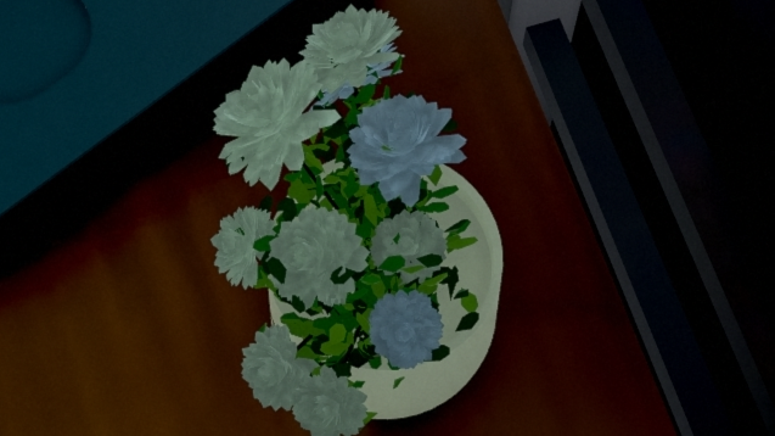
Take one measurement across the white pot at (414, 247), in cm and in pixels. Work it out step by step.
Actual size ≈ 12.1 cm
Edge pixels: (214, 264), (468, 181)
Apparent size = √((468 - 214)² + (264 - 181)²) = 267 px
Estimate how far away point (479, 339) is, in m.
0.674
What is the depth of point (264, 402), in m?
0.600
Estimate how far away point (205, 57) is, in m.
0.738
